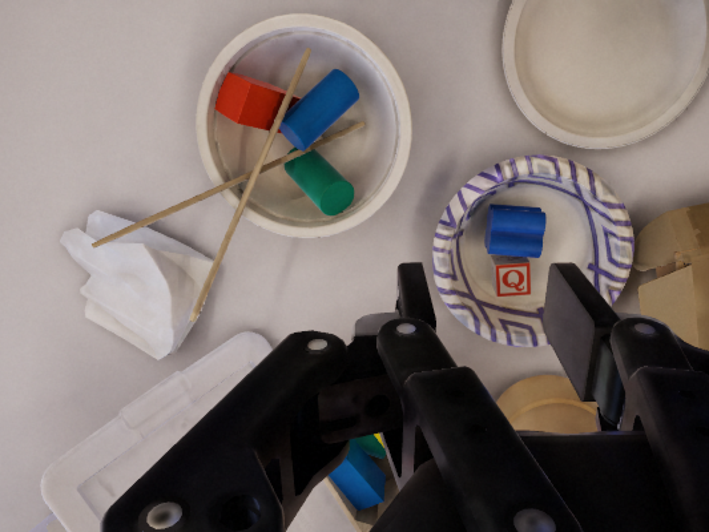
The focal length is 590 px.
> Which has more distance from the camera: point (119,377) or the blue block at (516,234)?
Point (119,377), it's more distant.
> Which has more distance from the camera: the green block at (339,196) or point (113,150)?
Point (113,150), it's more distant.
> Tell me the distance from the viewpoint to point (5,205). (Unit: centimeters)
Estimated at 52.3 centimeters.
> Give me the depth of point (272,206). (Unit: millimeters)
It's roughly 454 millimeters from the lens.
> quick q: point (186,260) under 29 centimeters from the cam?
no
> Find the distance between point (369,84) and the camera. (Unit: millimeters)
The camera is 450 millimeters from point (369,84).
